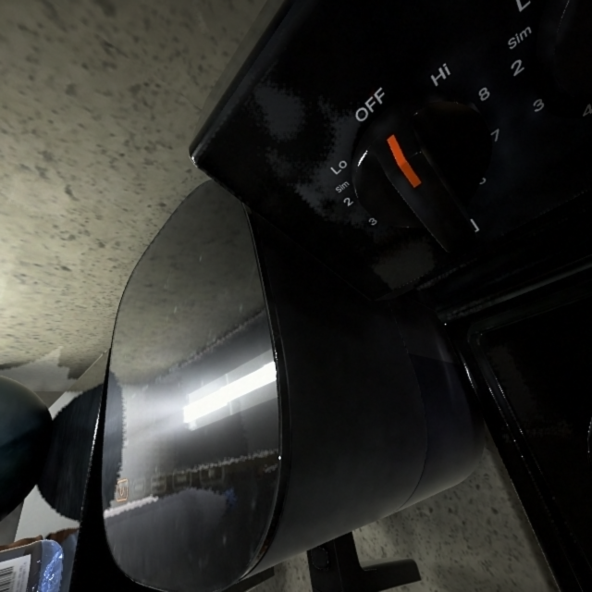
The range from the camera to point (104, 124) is 8.4 inches.
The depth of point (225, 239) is 7.2 inches.
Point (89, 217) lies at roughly 11.1 inches from the camera.
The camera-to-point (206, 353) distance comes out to 6.8 inches.
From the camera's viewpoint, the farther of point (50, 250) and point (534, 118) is point (50, 250).
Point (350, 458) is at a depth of 5.7 inches.
